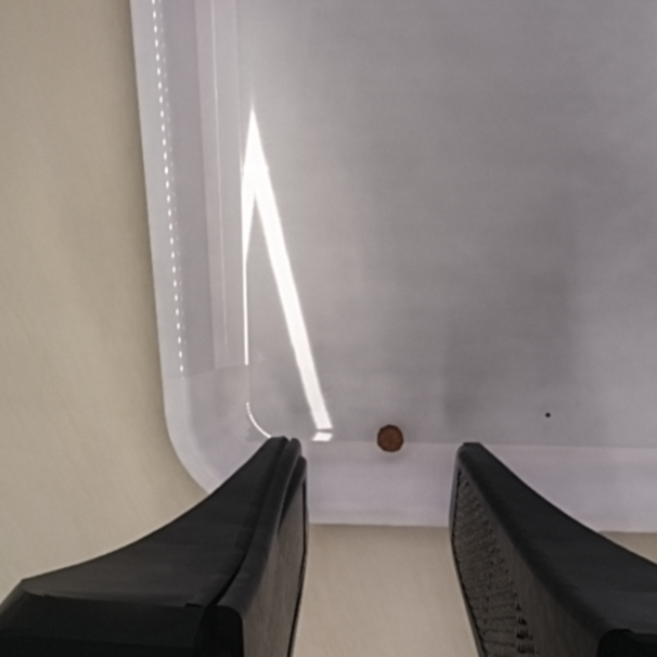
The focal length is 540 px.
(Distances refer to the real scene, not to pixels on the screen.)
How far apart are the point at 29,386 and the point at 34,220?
47 mm

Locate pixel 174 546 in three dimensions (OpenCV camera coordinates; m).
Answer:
(-0.020, 0.028, 0.069)

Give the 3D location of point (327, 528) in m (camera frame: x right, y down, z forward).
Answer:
(0.000, 0.060, 0.161)

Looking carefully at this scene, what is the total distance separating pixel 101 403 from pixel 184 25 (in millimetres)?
100

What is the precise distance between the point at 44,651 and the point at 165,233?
93 mm

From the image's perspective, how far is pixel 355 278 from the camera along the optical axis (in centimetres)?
13.5

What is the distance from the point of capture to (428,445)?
0.15m

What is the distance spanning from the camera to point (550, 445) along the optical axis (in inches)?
5.79

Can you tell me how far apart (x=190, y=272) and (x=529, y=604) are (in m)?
0.10

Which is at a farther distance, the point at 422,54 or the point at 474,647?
the point at 474,647

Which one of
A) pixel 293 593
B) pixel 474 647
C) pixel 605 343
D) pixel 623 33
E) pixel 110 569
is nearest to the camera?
pixel 110 569

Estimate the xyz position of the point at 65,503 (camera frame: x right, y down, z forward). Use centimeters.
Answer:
(-7.9, 5.3, 16.1)

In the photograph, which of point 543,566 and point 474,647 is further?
point 474,647

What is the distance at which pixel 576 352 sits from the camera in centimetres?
13.9

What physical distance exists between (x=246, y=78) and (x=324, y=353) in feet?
0.23

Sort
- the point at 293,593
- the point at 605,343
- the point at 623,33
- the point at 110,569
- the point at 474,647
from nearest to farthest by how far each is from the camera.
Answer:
the point at 110,569, the point at 293,593, the point at 623,33, the point at 605,343, the point at 474,647

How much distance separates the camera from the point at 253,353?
0.466 feet

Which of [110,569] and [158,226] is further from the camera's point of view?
[158,226]

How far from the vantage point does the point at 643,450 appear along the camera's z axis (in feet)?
0.48

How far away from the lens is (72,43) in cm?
12.5

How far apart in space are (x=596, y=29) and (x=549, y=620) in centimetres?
11.8

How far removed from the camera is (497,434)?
147mm

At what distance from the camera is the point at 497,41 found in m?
0.12
